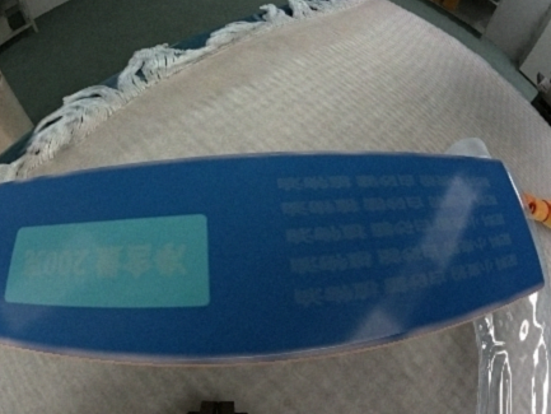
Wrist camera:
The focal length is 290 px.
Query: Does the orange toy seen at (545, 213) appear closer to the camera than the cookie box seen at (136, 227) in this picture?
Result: No
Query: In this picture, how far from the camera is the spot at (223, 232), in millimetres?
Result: The depth is 54 millimetres.
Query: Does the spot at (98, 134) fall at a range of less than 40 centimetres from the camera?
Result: Yes
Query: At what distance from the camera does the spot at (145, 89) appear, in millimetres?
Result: 206 millimetres or so.
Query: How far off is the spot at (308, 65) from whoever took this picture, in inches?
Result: Close to 9.7 inches.
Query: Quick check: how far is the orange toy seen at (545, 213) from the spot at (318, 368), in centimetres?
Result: Around 25.3 centimetres.
